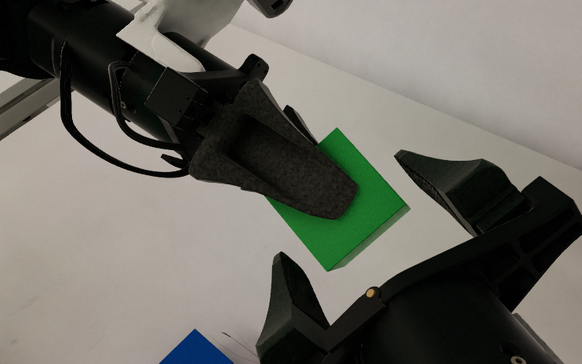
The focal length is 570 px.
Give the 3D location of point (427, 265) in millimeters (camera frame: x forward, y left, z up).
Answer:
(207, -50, -31)

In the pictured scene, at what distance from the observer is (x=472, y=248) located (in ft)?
0.679

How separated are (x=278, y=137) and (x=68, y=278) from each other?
423 mm

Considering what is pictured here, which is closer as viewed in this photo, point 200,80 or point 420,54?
point 200,80

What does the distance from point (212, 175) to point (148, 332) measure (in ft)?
1.109

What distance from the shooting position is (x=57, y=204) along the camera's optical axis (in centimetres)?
67.8

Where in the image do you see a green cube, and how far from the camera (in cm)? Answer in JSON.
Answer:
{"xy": [323, 236], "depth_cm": 26.7}

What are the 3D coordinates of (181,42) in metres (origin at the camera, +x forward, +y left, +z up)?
(0.307, 0.059, 0.076)

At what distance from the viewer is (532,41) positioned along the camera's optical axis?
1.833ft

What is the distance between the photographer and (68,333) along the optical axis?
1.837ft

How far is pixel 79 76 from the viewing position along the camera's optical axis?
31.4 cm

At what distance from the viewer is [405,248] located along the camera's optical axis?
57.8 centimetres

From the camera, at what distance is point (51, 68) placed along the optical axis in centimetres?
33.1

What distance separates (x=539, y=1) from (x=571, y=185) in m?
0.200

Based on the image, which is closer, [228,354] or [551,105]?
[228,354]

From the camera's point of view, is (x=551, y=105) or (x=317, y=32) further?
(x=317, y=32)

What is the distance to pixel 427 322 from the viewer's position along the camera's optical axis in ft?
0.624

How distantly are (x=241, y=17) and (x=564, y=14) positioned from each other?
1.586 feet
